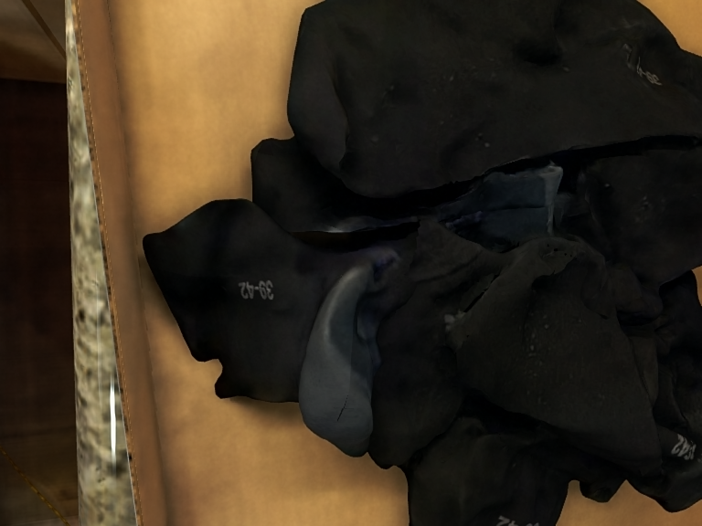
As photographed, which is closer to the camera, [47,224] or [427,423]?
[427,423]

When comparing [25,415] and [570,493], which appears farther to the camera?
[25,415]

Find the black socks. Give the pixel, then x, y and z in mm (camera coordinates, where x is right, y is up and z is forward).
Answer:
(545,395), at (78, -54, 233)

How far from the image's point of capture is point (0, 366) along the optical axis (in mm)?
982

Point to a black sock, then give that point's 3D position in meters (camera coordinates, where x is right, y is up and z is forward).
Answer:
[288,326], at (-0.023, -0.023, 0.213)

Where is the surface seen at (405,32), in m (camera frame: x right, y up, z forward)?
(0.021, 0.088, 0.222)

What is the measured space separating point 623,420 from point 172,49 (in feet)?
0.72

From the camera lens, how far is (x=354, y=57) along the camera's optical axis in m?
0.21

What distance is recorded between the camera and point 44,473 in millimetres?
1033

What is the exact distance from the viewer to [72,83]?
0.21 meters

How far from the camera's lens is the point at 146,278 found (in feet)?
0.70

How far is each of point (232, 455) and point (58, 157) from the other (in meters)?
0.88

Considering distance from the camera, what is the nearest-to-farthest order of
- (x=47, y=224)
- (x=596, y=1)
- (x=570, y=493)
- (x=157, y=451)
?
(x=157, y=451) < (x=596, y=1) < (x=570, y=493) < (x=47, y=224)

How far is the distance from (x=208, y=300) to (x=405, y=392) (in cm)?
8.5

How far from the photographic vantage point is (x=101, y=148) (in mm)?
170

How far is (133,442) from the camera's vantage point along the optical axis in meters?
0.18

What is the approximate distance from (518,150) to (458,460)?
0.12 metres

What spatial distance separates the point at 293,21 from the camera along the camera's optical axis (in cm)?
21.6

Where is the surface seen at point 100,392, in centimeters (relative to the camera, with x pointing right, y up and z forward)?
(-9.6, -4.9, 22.1)
